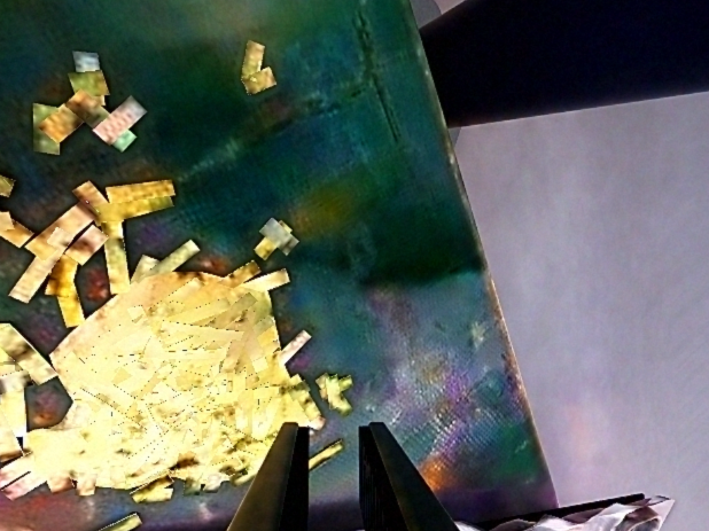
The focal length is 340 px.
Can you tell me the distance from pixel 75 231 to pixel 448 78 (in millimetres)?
526

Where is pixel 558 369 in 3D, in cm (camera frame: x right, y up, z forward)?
(83.9, -43.5, 154.1)

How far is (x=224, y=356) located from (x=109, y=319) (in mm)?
38

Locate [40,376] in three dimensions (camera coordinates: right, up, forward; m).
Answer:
(-0.097, -0.034, 0.097)

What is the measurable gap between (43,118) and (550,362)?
5.657 ft

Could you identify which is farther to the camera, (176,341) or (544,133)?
(544,133)

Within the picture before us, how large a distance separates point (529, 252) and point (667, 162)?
2.395 ft

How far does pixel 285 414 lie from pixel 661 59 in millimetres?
405

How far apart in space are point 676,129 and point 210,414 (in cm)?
191.7

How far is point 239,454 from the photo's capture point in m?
0.134

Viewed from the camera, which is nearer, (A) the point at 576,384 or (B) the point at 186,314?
(B) the point at 186,314

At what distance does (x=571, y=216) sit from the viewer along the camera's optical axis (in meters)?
1.318

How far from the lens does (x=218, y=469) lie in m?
0.132

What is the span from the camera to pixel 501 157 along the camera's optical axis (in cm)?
111.0

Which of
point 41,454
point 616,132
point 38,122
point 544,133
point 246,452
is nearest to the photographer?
point 38,122

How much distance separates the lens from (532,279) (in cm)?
132.2

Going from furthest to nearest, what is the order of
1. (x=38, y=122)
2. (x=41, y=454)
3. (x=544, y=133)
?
(x=544, y=133) > (x=41, y=454) > (x=38, y=122)

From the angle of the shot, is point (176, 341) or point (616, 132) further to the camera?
point (616, 132)

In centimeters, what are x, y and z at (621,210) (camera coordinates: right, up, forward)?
(101.5, 21.5, 142.8)

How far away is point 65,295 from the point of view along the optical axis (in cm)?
9.5

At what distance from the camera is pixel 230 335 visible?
0.117 metres

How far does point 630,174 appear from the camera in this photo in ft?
4.569

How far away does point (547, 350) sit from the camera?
1.475m
